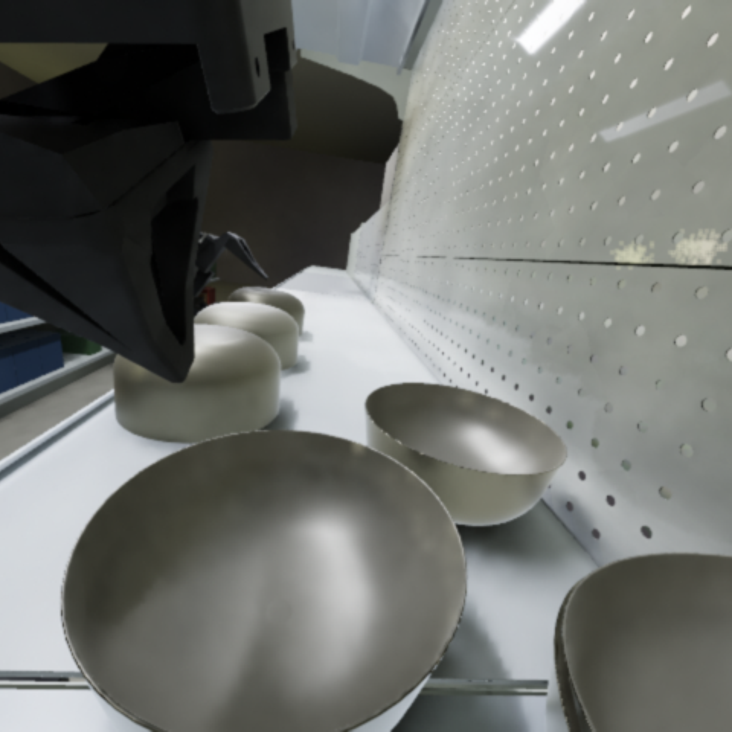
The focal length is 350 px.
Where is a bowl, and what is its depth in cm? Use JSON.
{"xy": [311, 593], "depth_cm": 14.7}
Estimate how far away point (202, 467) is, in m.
0.16
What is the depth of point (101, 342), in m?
0.10
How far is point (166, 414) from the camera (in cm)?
23.9
